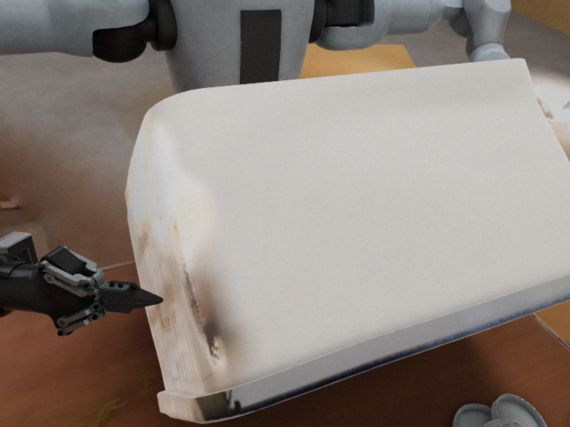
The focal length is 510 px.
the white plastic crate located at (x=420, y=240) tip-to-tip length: 544 millimeters
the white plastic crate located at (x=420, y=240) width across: 294 millimeters
